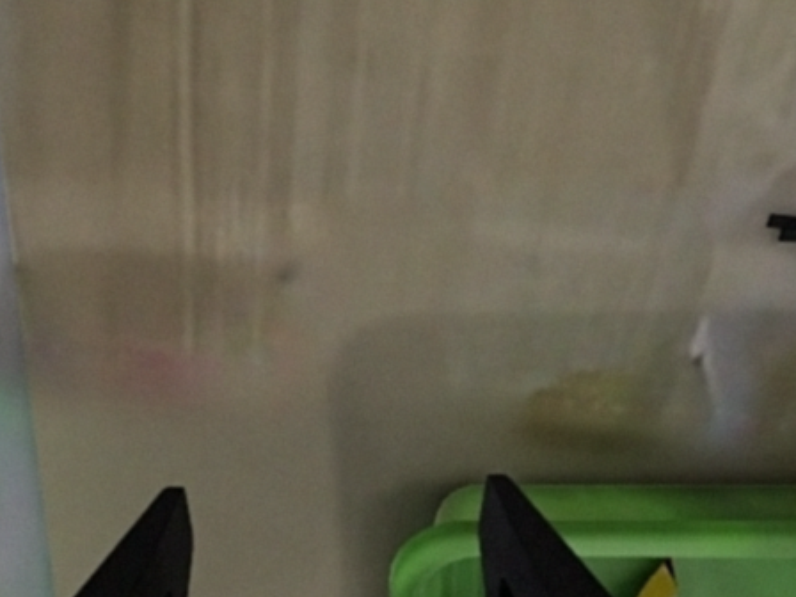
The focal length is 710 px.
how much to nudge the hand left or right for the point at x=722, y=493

right by 14.4 cm

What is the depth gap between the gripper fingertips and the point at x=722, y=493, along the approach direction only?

10.1 cm

